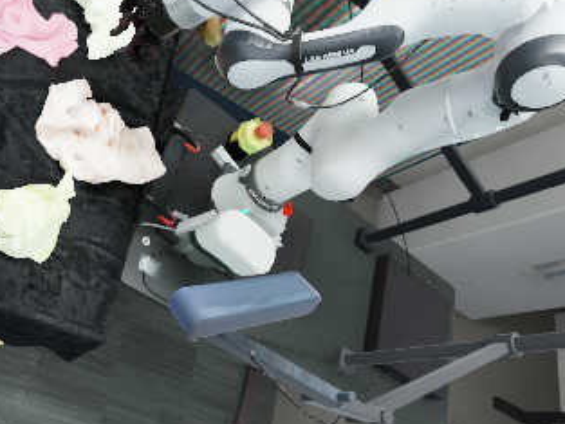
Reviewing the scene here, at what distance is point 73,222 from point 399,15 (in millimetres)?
624

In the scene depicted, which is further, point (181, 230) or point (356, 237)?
point (356, 237)

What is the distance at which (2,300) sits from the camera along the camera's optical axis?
0.768m

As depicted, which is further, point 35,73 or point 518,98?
point 35,73

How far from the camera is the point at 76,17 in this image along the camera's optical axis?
108.1cm

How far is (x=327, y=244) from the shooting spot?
5.165 feet

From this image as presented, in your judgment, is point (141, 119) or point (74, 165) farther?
point (141, 119)

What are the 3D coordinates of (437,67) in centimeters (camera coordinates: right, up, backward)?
(54.5, 54.3, -232.1)

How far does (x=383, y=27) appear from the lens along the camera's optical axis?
783mm

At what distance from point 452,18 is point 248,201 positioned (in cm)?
53.7

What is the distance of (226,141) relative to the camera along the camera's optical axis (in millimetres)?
1400

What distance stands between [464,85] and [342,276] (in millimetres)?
757

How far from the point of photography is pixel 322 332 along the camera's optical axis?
1.439 meters

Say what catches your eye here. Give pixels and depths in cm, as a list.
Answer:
- pink cloth (11, 8): 96.0 cm
- yellow-green cloth (31, 233): 78.7 cm

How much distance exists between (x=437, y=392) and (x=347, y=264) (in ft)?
1.533

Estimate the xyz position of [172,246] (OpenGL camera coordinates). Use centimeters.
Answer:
(-26.7, -8.2, -116.6)

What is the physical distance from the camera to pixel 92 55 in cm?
105.5

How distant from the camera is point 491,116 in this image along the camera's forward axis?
36.48 inches
